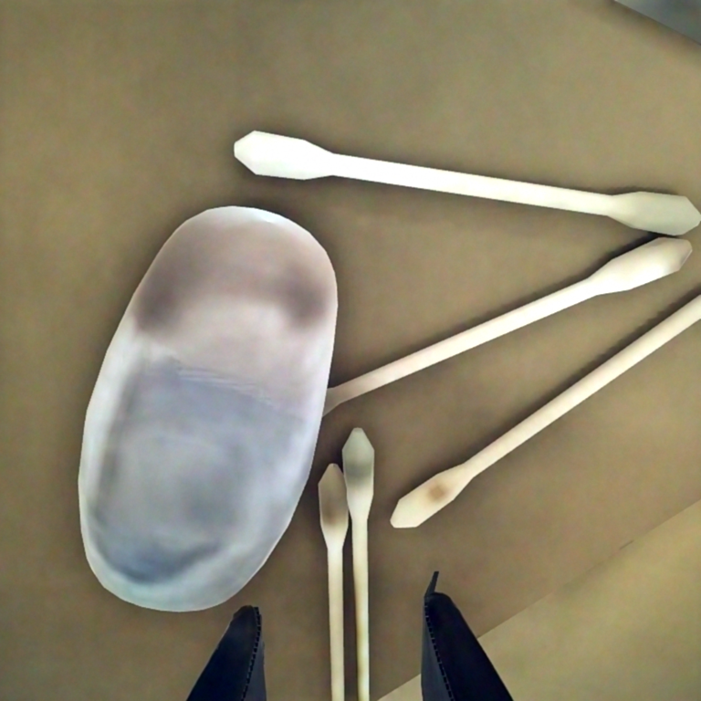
Prompt: Please tell me the depth of the point at x=356, y=475 as seen from the camera. [inches] A rough figure will do.
Response: About 3 inches from the camera.

Prompt: Give me the range from the camera to the point at x=648, y=505. [inches] A rough figure will do.
Response: Estimated at 4 inches.

Prompt: Which of the two, the point at x=186, y=462 or the point at x=63, y=580, is further from the camera?
Response: The farther one is the point at x=63, y=580.

Prompt: Say the depth of the point at x=580, y=252. [inches] A rough figure will do.
Response: I'd estimate 3 inches.

